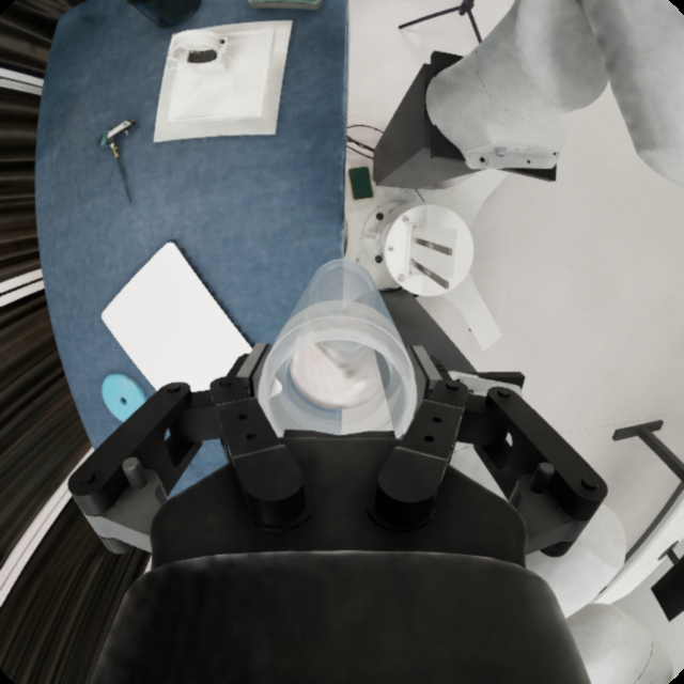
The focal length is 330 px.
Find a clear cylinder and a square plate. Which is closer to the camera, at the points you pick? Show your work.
Clear cylinder: at (336, 305), depth ~ 13.6 cm
Square plate: at (230, 67), depth ~ 31.5 cm
Compare the depths: 13.6 < 31.5
Answer: clear cylinder
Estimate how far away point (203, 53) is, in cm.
28.0
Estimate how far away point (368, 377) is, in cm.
18.4
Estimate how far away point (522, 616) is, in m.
0.02
